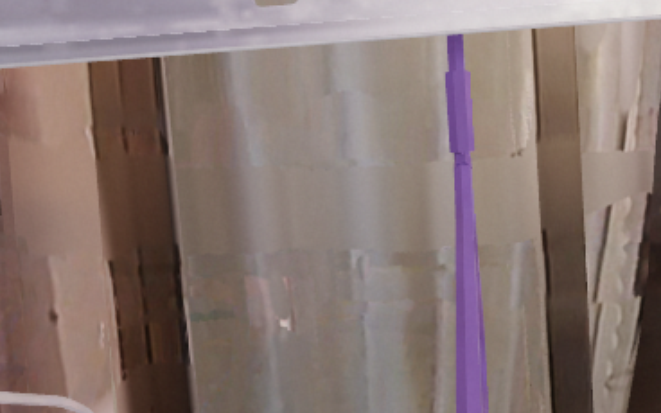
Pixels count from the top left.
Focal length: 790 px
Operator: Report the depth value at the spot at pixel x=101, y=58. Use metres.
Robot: Approx. 0.263 m
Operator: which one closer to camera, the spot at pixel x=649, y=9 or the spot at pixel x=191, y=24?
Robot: The spot at pixel x=649, y=9
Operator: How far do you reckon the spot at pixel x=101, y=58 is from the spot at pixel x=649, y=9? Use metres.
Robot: Approx. 0.167 m
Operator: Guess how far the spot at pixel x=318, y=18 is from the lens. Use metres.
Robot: Approx. 0.247 m
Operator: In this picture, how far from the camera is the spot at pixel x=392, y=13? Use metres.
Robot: Approx. 0.242 m
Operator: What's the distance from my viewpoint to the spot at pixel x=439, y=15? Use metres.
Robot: Approx. 0.236 m
